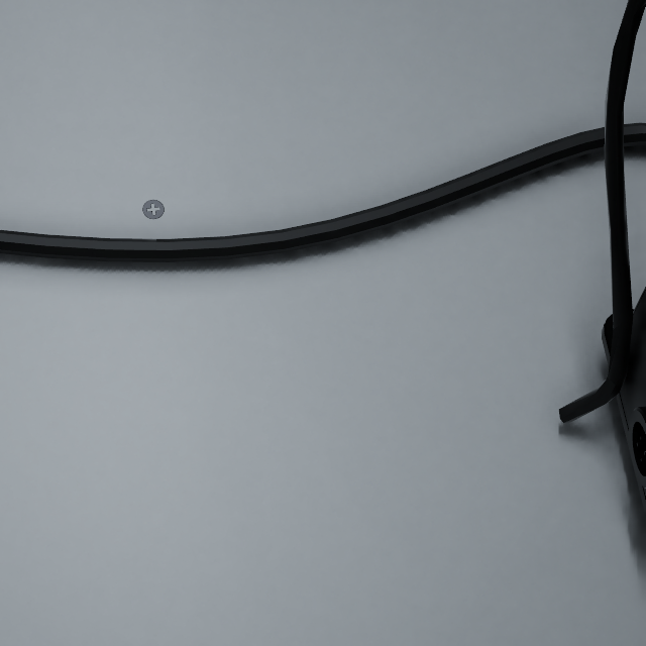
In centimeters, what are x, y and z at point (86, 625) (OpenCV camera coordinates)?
(-5.2, 6.6, 53.8)

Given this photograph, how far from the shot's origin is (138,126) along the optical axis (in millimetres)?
587

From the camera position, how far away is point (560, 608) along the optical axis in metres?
0.549

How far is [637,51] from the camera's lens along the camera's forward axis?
60.7 cm

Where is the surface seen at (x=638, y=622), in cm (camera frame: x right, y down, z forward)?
(7.0, 6.7, 54.9)

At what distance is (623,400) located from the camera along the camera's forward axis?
21.76 inches

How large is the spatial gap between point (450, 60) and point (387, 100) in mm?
20

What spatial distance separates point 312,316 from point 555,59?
93 millimetres

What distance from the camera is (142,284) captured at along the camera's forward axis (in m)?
0.571

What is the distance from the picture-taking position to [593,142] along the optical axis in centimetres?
58.8

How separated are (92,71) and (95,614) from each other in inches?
5.32

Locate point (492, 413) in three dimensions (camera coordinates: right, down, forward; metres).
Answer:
(0.039, 0.021, 0.566)

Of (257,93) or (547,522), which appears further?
(257,93)

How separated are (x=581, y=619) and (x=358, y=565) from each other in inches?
2.01

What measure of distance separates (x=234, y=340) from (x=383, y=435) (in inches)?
1.60

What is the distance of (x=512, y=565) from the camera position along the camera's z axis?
0.552 meters

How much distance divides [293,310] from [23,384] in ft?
0.212

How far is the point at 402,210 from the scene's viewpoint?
1.894 feet

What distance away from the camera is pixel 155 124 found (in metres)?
0.588

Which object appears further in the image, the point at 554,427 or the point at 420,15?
the point at 420,15
